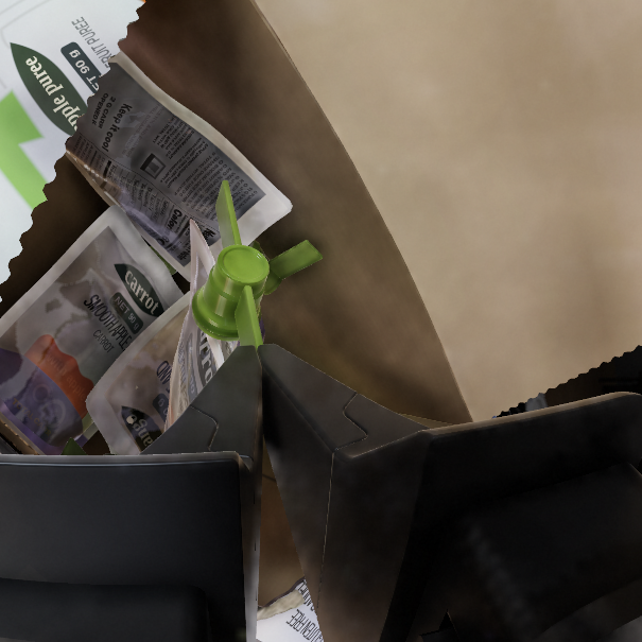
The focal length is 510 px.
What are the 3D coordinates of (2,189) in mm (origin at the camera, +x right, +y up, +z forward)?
(-61, 25, 83)

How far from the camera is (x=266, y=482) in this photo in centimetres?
28.1

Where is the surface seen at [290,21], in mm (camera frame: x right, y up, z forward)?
(-7, 91, 138)

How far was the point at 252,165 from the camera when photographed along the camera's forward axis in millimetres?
188

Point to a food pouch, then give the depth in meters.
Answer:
(224, 296), 0.120 meters

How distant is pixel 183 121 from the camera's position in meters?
0.180

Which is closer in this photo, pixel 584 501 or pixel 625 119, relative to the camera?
pixel 584 501

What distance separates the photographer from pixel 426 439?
0.041m

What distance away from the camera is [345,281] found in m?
0.219

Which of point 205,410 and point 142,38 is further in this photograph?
point 142,38

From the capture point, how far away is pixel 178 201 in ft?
0.662

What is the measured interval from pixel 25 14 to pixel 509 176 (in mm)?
142

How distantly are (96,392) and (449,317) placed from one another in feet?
0.471

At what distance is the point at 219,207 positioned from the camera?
0.458 feet

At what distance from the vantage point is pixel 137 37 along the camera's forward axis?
0.561 feet

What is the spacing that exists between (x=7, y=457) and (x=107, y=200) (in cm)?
21.5

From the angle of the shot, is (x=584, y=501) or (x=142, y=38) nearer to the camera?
(x=584, y=501)

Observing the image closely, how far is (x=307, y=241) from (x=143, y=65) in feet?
0.328
